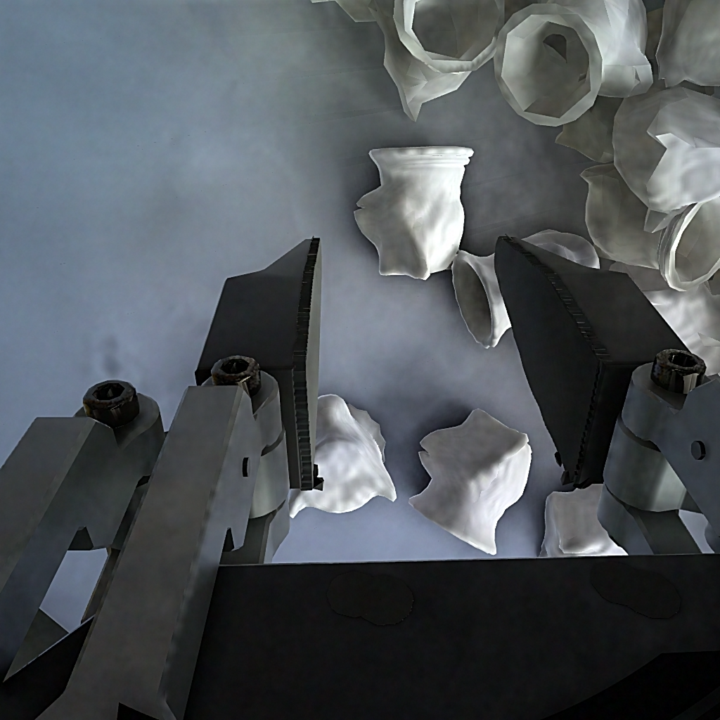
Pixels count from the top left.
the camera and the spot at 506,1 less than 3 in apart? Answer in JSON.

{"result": false}

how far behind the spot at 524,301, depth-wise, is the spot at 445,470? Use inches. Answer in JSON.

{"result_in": 2.0}

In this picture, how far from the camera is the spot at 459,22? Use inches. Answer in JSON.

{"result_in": 6.1}

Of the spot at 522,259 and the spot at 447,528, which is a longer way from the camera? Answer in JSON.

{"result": "spot at 447,528"}

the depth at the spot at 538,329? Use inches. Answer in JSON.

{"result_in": 4.1}

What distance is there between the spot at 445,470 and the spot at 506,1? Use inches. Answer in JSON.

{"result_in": 4.4}

